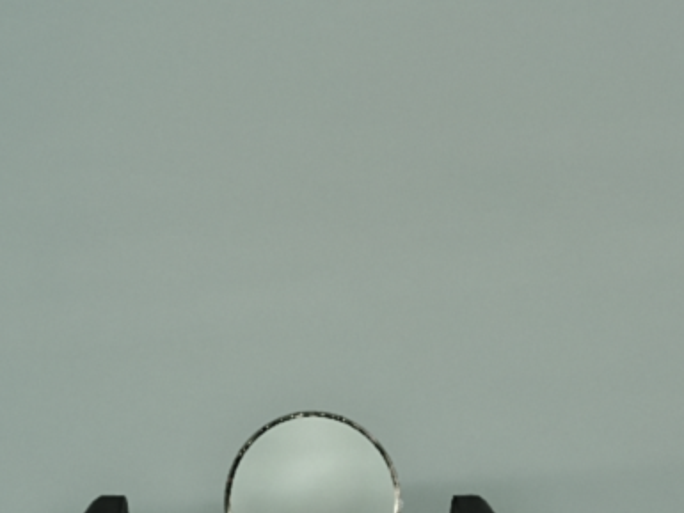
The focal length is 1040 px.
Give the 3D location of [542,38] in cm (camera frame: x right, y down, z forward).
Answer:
(3.3, -3.6, 17.2)

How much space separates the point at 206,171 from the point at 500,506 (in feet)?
0.217

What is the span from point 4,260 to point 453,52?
3.11 inches

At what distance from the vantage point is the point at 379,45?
0.559 feet

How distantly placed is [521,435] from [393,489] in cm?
7.1

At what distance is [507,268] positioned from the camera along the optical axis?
6.25 inches

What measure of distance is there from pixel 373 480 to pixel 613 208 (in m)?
0.091

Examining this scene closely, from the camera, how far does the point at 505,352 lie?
15.4 centimetres

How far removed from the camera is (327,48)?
170 millimetres

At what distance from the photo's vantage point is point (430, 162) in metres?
0.164

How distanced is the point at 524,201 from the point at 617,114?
0.022 metres

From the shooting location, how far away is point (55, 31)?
0.554 feet

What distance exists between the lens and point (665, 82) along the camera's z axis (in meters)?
0.170

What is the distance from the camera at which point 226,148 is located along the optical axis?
163 millimetres

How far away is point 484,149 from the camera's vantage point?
0.541 feet

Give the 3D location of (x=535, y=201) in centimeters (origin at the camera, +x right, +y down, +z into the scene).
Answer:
(3.0, -0.9, 16.2)

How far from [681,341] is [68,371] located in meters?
0.090

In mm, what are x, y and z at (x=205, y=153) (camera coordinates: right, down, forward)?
(-22, -16, 163)
